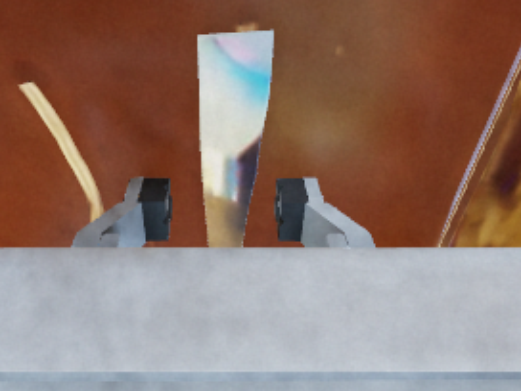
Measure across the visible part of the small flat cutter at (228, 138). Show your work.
Real span ≈ 2.1 cm
Endpoints: (201, 138), (260, 138)
Span in pixels = 260 - 201 = 59 px
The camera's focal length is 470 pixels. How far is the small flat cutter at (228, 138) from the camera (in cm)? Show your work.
Depth = focal length * real span / span in pixels = 470 * 2.1 / 59 = 16.7 cm
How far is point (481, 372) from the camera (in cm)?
9.7
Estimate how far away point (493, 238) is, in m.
0.332
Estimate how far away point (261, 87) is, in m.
0.158
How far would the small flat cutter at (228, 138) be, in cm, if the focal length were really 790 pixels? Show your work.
Depth = focal length * real span / span in pixels = 790 * 2.1 / 59 = 28.1 cm
